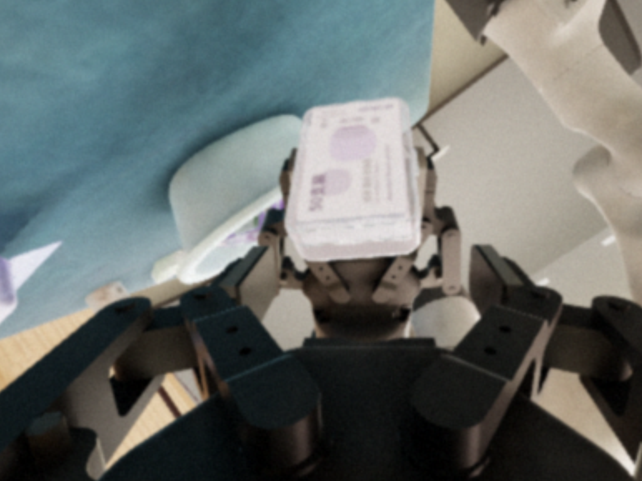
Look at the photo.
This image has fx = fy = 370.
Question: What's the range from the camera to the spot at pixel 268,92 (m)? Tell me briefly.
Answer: The distance from the camera to the spot at pixel 268,92 is 0.361 m.

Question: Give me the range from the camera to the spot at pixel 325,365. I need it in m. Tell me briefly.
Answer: In this image, the depth of the spot at pixel 325,365 is roughly 0.080 m.

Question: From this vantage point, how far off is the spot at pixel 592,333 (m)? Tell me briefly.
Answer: The depth of the spot at pixel 592,333 is 0.087 m.

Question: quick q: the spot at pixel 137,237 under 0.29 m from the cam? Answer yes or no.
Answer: No

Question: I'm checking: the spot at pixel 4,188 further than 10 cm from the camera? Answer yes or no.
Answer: Yes

